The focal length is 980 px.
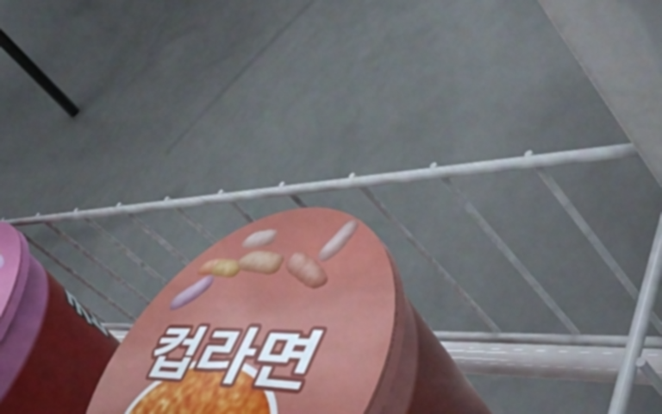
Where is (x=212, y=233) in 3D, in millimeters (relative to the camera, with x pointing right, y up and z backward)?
(-135, -30, -1118)

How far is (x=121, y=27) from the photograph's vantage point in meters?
1.739

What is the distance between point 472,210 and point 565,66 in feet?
2.323

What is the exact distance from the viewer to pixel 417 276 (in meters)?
0.860

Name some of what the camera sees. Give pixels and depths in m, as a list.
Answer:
- white wire rack [635, 75]: 0.171 m

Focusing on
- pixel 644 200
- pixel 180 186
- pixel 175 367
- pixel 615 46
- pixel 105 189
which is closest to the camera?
pixel 615 46

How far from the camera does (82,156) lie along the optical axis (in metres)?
1.488

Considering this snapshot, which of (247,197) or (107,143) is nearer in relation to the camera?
(247,197)

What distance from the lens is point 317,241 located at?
0.776ft

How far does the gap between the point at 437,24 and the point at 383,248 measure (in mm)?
906

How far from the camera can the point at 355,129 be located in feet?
3.497

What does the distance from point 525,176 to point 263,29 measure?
2.029 ft

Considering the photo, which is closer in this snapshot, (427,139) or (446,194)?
(446,194)

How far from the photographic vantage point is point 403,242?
900 millimetres

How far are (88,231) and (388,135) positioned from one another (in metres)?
0.500

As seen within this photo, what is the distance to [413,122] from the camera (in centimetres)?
100.7

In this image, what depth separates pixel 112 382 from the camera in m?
0.254

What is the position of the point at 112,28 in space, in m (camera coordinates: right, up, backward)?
(-0.394, 0.321, -1.762)
